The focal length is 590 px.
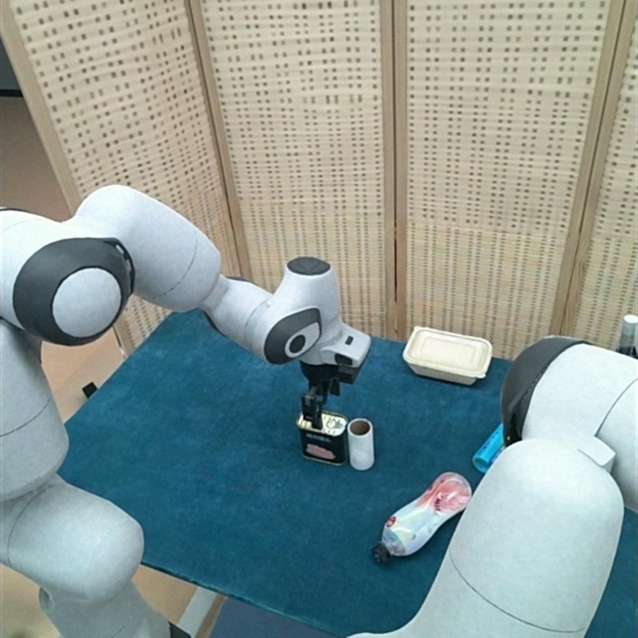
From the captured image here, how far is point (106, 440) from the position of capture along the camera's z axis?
1294 millimetres

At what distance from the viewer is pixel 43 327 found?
1.742 ft

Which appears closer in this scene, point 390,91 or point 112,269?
point 112,269

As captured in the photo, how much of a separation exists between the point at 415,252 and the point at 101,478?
1.047 m

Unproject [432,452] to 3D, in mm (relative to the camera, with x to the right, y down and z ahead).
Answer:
(227, 266, 1186)

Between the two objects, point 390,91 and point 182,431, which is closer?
point 182,431

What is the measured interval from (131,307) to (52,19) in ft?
2.254

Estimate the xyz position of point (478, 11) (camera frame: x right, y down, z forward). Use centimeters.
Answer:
(35.3, -68.3, 132.1)

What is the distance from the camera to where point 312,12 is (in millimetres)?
1415

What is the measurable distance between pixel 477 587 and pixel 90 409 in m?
1.150

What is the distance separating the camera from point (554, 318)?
1.681 meters

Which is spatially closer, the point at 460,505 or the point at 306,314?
the point at 306,314

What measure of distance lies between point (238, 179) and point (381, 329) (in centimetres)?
67.1

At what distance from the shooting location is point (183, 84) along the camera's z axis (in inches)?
57.52

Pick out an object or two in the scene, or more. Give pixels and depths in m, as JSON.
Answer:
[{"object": "beige lidded food container", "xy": [459, 378], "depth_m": 1.308}, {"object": "cardboard tube", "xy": [356, 442], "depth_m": 1.120}]

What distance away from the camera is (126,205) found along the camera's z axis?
626 millimetres

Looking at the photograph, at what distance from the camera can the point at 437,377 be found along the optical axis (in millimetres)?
1348

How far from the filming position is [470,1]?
131.5 cm
